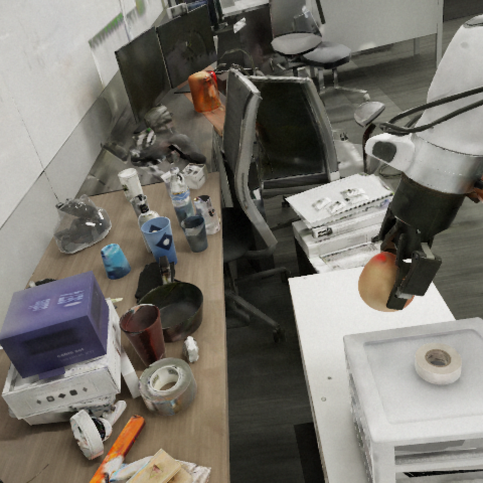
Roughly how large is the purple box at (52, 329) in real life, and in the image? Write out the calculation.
Physical span ≈ 22.1 cm
Edges: (0, 344), (108, 313)
Span in the image = √((108 - 0)² + (344 - 313)²) = 112 px
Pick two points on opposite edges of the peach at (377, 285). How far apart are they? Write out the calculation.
Physical span ≈ 7.6 cm
Edges: (376, 254), (379, 310)
Span in the image = √((379 - 376)² + (310 - 254)²) = 56 px
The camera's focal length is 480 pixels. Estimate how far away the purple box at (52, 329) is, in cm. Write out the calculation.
Distance from the camera = focal length × physical span / span in the image = 480 × 22.1 / 112 = 94.7 cm
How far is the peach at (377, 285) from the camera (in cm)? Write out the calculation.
Distance from the camera = focal length × physical span / span in the image = 480 × 7.6 / 56 = 65.1 cm
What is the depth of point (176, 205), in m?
1.552
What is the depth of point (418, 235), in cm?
57.7
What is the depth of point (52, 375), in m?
0.936
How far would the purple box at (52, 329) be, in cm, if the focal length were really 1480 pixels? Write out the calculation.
Distance from the camera = focal length × physical span / span in the image = 1480 × 22.1 / 112 = 292.0 cm
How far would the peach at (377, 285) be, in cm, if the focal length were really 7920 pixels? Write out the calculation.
Distance from the camera = focal length × physical span / span in the image = 7920 × 7.6 / 56 = 1074.9 cm
